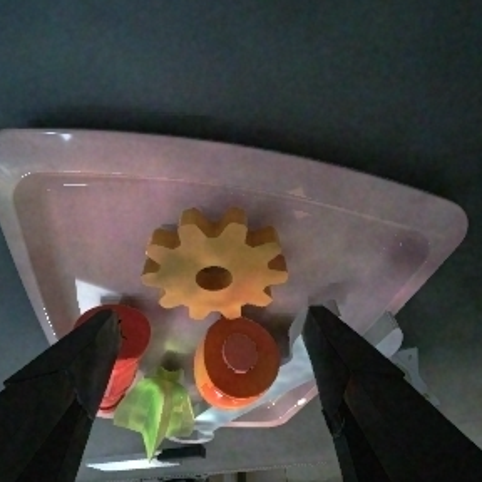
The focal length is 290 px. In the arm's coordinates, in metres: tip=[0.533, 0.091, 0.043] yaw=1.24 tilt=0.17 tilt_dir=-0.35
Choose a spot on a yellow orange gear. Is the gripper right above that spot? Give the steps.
Yellow orange gear: at (178, 255)
Spot straight below the gripper: (214, 260)
Offset right in the picture ≈ -0.012 m
Offset up in the picture ≈ 0.013 m
Picture right, in the arm's axes = (cos(yaw), sin(yaw)) = (cos(1.24), sin(1.24)) = (0.325, 0.946)
Picture up, in the arm's axes = (-sin(yaw), cos(yaw)) = (-0.946, 0.325)
Move = offset right × picture right + offset up × picture up = -0.012 × (0.325, 0.946) + 0.013 × (-0.946, 0.325) = (-0.016, -0.007) m
Target = tip + move = (0.533, 0.091) + (-0.016, -0.007) = (0.517, 0.084) m
Distance to move = √((-0.016)² + (-0.007)²) = 0.017 m
Lined up (within 0.02 m)? 0.017 < 0.02, so yes
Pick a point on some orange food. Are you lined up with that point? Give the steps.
Orange food: at (246, 374)
Spot straight below the gripper: (214, 260)
Offset right in the picture ≈ 0.013 m
Offset up in the picture ≈ -0.038 m
Picture right, in the arm's axes = (cos(yaw), sin(yaw)) = (cos(1.24), sin(1.24)) = (0.325, 0.946)
Picture up, in the arm's axes = (-sin(yaw), cos(yaw)) = (-0.946, 0.325)
Move = offset right × picture right + offset up × picture up = 0.013 × (0.325, 0.946) + (-0.038) × (-0.946, 0.325) = (0.040, 0.000) m
Target = tip + move = (0.533, 0.091) + (0.040, 0.000) = (0.573, 0.091) m
Distance to move = √(0.040² + 0.000²) = 0.040 m
Lined up (within 0.02 m)? 0.040 ≥ 0.02, so no
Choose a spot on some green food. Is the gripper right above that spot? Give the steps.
Green food: at (168, 397)
Spot straight below the gripper: (214, 260)
Offset right in the picture ≈ -0.026 m
Offset up in the picture ≈ -0.081 m
Picture right, in the arm's axes = (cos(yaw), sin(yaw)) = (cos(1.24), sin(1.24)) = (0.325, 0.946)
Picture up, in the arm's axes = (-sin(yaw), cos(yaw)) = (-0.946, 0.325)
Move = offset right × picture right + offset up × picture up = -0.026 × (0.325, 0.946) + (-0.081) × (-0.946, 0.325) = (0.068, -0.051) m
Target = tip + move = (0.533, 0.091) + (0.068, -0.051) = (0.601, 0.040) m
Distance to move = √(0.068² + (-0.051)²) = 0.085 m
Lined up (within 0.02 m)? 0.085 ≥ 0.02, so no
